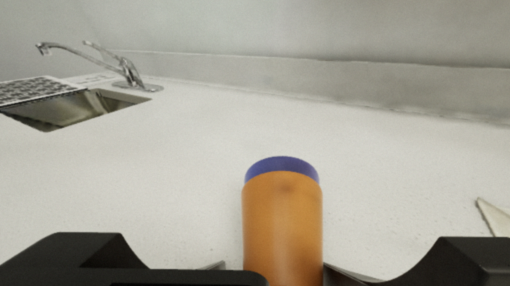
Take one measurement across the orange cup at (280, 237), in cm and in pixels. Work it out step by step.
Actual size ≈ 6.0 cm
Edges: (242, 237), (323, 237)
Apparent size = 323 − 242 = 81 px
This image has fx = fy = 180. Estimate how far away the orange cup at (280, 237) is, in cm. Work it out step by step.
Depth = focal length × actual size / apparent size = 180 × 6.0 / 81 = 13.3 cm
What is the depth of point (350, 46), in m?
0.455
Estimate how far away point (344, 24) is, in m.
0.438
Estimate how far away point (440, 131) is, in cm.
36.6
